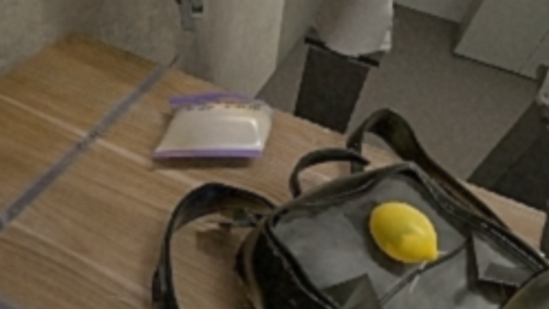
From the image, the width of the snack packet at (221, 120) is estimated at 15.4 cm.
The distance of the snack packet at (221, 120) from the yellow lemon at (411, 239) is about 32.1 cm.
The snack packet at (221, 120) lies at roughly 57.6 cm from the camera.
